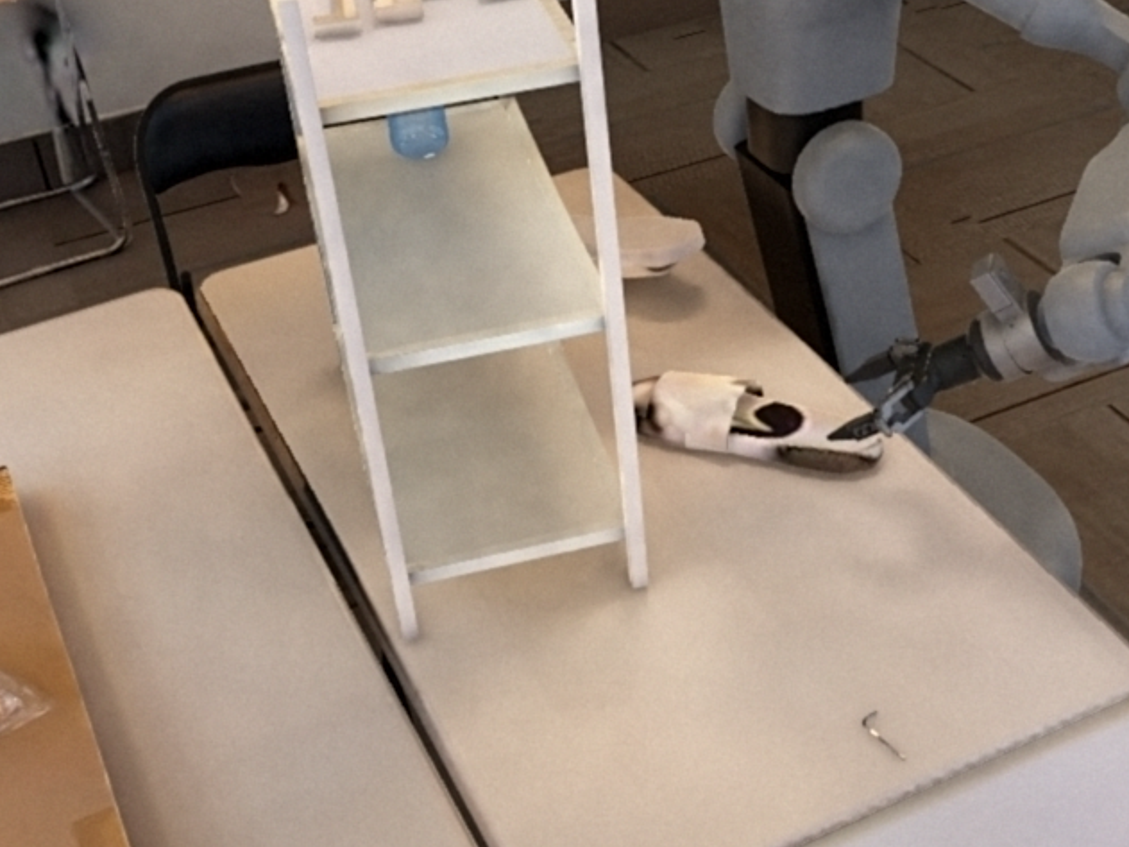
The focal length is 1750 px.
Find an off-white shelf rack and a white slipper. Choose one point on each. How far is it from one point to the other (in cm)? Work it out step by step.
Off-white shelf rack: pixel (473, 373), depth: about 202.1 cm
White slipper: pixel (686, 396), depth: about 198.0 cm
Gap across the image: about 24.6 cm
Depth gap = 202.1 - 198.0 = 4.1 cm
Distance = sqrt(gap across the image^2 + depth gap^2) = sqrt(24.6^2 + 4.1^2) = 24.9 cm
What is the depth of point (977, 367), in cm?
172.8
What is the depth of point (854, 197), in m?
2.201
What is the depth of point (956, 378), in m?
1.746
